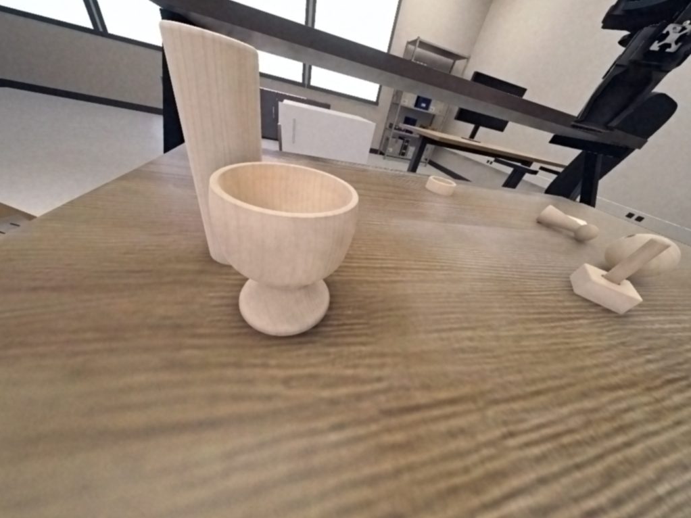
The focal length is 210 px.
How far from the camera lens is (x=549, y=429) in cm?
7.7

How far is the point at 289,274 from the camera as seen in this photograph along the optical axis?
0.062 m

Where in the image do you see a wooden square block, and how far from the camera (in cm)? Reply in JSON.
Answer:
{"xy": [600, 294], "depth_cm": 15.0}

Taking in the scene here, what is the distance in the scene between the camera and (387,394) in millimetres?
76

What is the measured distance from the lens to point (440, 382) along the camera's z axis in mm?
83

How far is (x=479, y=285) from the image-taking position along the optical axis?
5.60 inches

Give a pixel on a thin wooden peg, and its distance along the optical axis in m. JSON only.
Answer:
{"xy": [650, 253], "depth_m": 0.135}

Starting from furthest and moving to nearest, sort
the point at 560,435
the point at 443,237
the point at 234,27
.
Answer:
the point at 234,27 → the point at 443,237 → the point at 560,435

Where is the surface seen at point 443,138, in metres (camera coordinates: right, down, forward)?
(0.724, -0.886, 1.511)

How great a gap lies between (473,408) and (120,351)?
127mm

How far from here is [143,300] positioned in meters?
0.086

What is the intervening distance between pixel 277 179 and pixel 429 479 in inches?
4.42

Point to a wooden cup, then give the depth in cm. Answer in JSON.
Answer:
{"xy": [266, 205], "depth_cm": 8.3}

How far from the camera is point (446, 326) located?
10.7 cm

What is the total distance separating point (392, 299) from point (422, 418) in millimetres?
54

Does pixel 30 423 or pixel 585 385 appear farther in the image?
pixel 585 385

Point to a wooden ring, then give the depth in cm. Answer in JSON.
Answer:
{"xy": [437, 186], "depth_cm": 30.0}

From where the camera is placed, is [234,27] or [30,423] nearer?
[30,423]

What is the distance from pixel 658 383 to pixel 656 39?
7.59 inches

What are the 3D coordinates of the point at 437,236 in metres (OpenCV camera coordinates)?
(0.086, -0.021, 0.191)

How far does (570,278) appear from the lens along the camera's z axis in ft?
0.573
